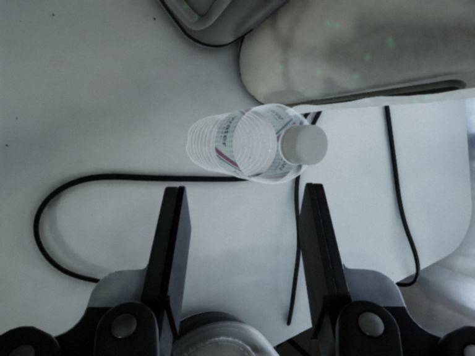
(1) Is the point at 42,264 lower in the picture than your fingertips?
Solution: Yes.
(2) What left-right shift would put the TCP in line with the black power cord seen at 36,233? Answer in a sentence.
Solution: To be in line with the black power cord seen at 36,233, the fingertips should slide 190 mm left.
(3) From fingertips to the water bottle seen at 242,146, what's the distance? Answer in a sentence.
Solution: The distance separating the water bottle seen at 242,146 from the fingertips is 148 mm.
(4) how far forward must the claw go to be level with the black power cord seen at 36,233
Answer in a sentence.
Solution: Counting only the direction the gripper points, the black power cord seen at 36,233 is ahead of the jaw tips by 129 mm.
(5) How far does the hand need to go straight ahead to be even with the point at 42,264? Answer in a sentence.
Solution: The forward offset of the point at 42,264 from the gripper's fingertips along the gripper's axis is 121 mm.
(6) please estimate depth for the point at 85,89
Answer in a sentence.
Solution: The camera is separated from the point at 85,89 by 346 mm.
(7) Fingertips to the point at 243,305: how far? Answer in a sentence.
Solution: Measured from the fingertips, the point at 243,305 is 369 mm away.
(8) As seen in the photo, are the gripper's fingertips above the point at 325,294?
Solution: Yes.
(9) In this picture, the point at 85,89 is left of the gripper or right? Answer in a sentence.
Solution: Aligning the TCP with the point at 85,89 requires a shift to the left.
